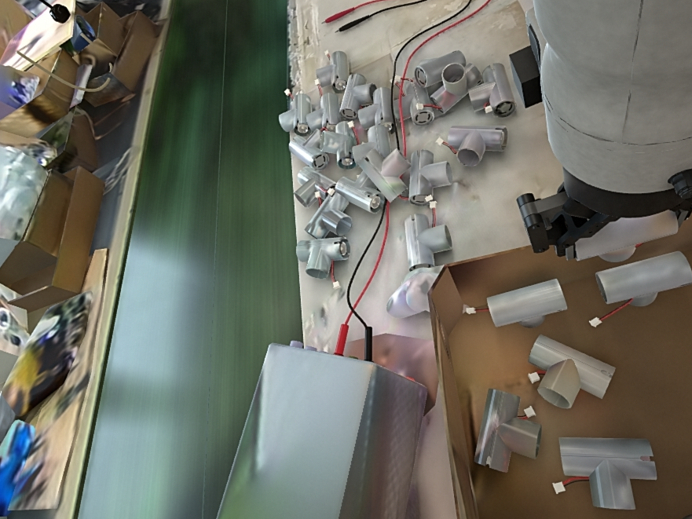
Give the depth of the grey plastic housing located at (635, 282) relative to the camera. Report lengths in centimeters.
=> 40.0 cm
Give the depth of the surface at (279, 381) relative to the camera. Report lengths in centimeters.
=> 41.8 cm
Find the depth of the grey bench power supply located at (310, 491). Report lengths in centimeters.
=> 36.3 cm
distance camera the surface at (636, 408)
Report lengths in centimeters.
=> 40.7 cm
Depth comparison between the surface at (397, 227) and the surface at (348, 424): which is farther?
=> The surface at (397, 227)
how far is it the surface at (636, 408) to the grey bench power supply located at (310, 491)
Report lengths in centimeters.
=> 31.2 cm
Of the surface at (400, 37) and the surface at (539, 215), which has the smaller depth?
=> The surface at (539, 215)
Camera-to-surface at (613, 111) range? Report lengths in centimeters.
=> 16.7 cm
